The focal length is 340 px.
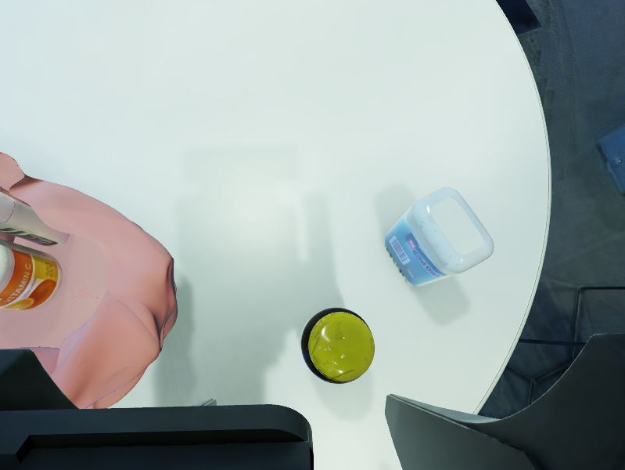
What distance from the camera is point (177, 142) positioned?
362 millimetres

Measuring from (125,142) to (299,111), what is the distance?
0.630 ft

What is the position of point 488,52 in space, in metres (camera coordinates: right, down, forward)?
(0.202, -0.211, 0.411)

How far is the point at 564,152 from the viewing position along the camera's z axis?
5.174ft

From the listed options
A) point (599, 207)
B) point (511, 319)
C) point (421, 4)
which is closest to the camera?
point (511, 319)

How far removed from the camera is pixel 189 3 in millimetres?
413

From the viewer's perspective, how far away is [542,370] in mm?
1353

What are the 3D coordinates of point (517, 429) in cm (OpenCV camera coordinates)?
(3.9, 3.8, 7.0)

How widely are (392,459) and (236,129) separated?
0.345 m

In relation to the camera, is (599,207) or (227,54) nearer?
(227,54)

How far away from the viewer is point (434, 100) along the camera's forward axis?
1.280ft

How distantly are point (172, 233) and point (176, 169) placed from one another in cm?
7.0

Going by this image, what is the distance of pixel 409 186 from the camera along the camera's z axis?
0.361m

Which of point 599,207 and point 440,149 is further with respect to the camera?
point 599,207

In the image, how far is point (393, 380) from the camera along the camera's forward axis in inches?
12.20

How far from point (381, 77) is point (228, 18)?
197 mm

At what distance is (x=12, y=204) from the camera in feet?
0.831
